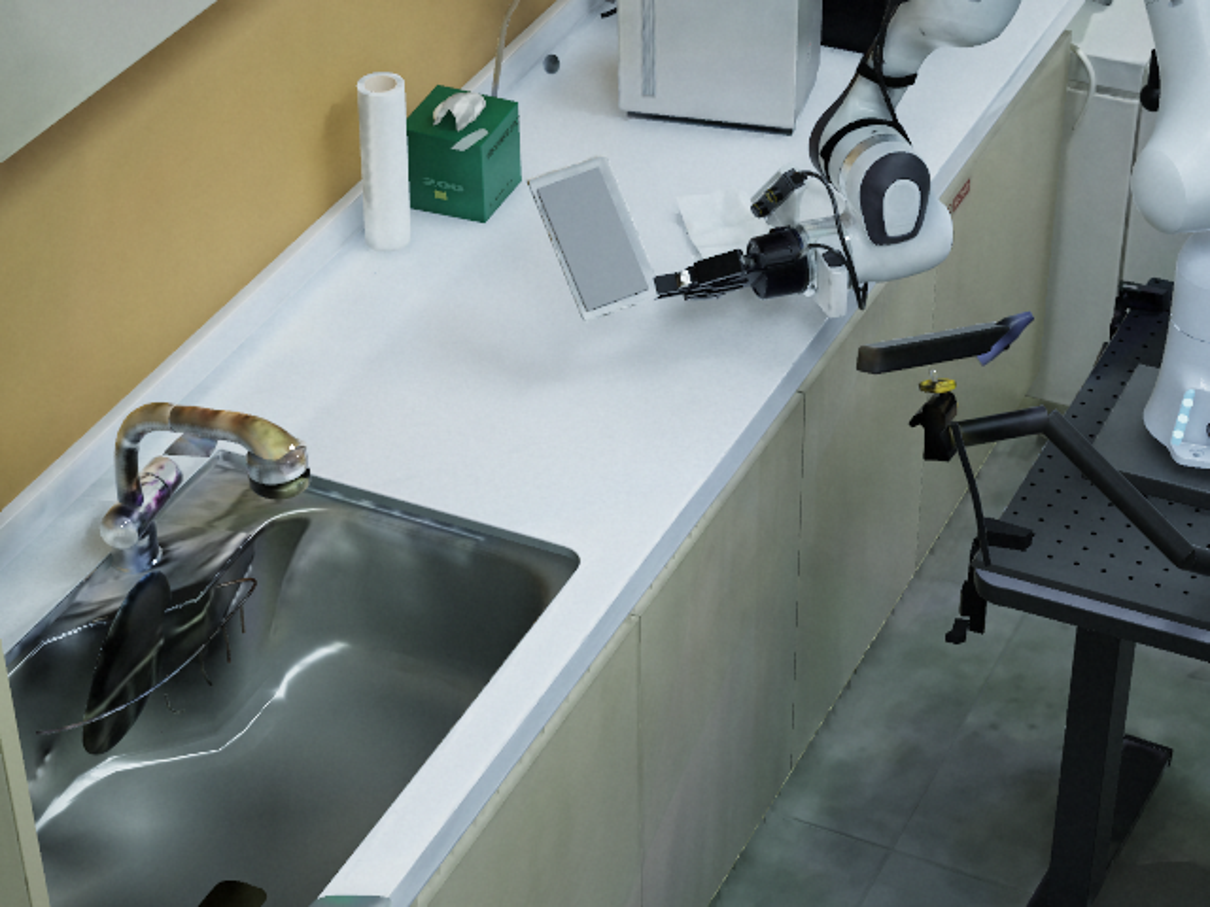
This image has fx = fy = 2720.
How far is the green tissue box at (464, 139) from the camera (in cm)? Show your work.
Physical size ~ 16.1 cm
Edge pixels: (464, 90), (464, 218)
Size in pixels = 218 - 90 = 128 px
Depth = focal length * physical size / size in pixels = 2720 * 16.1 / 128 = 342.1 cm
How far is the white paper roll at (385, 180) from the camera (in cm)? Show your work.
Physical size ~ 22.4 cm
Edge pixels: (380, 72), (389, 251)
Size in pixels = sqrt((389 - 380)**2 + (251 - 72)**2) = 179 px
Depth = focal length * physical size / size in pixels = 2720 * 22.4 / 179 = 340.4 cm
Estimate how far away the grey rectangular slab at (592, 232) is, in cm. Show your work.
Physical size ~ 17.7 cm
Edge pixels: (566, 166), (623, 309)
Size in pixels = sqrt((623 - 566)**2 + (309 - 166)**2) = 154 px
Depth = focal length * physical size / size in pixels = 2720 * 17.7 / 154 = 312.6 cm
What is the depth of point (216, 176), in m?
3.09
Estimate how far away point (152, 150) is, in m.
2.95
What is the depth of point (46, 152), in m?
2.77
